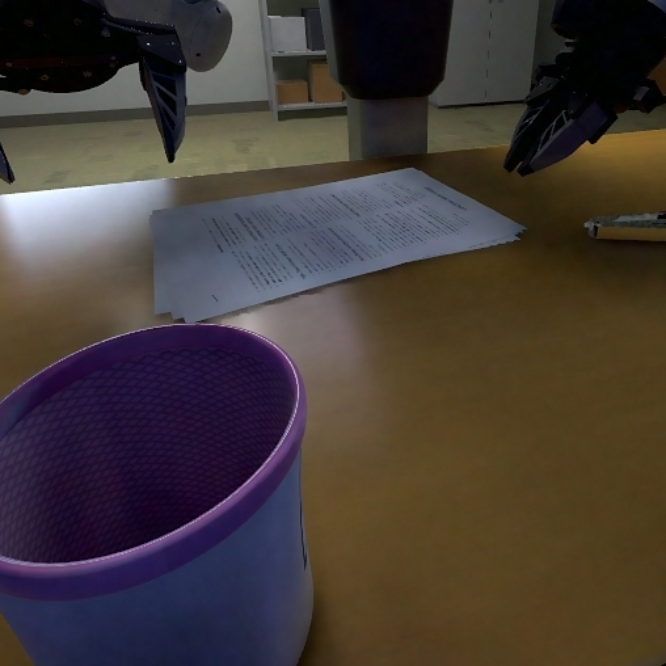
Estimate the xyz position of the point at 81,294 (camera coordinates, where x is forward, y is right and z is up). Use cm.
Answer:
(41.0, -17.8, 3.7)

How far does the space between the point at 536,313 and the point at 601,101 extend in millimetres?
192

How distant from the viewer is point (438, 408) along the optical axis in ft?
0.94

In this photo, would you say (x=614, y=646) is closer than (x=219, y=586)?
No

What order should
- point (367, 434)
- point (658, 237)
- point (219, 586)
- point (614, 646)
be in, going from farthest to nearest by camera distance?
point (658, 237) → point (367, 434) → point (614, 646) → point (219, 586)

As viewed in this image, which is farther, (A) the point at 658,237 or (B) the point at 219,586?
(A) the point at 658,237

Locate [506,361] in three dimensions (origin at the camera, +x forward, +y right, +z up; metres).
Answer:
(0.310, 0.108, -0.013)

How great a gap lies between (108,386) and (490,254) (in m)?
0.31

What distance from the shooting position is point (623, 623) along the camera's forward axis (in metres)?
0.20

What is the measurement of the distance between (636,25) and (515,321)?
269mm

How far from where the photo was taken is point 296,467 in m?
0.16

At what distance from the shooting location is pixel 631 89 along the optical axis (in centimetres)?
34.3

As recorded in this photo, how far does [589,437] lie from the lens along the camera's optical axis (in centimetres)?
26.1

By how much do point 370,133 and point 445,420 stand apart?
492 millimetres

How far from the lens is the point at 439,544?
0.753 feet

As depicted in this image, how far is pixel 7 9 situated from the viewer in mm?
300

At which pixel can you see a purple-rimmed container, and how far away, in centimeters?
[112,591], 13.0 centimeters

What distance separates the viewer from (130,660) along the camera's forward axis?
0.485ft
